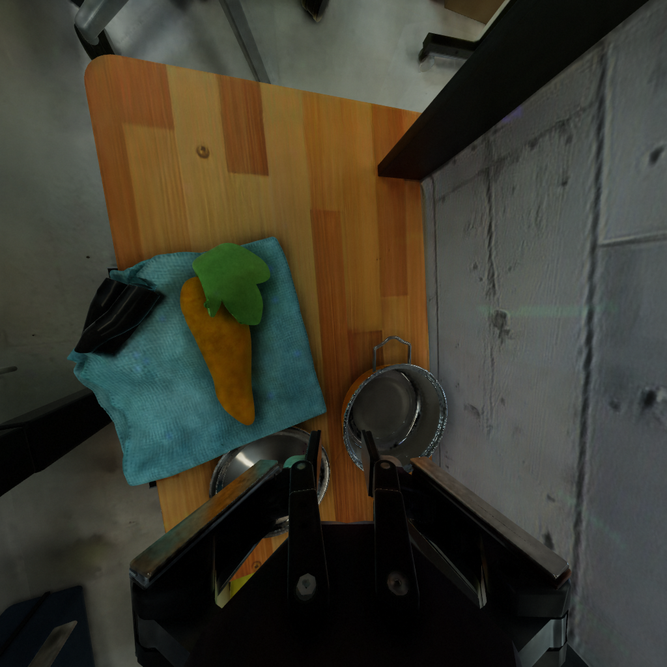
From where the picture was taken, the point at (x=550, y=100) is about 12.2 centimetres away.
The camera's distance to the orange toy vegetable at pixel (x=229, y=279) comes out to 13.4 centimetres.
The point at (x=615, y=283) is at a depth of 10.7 centimetres.
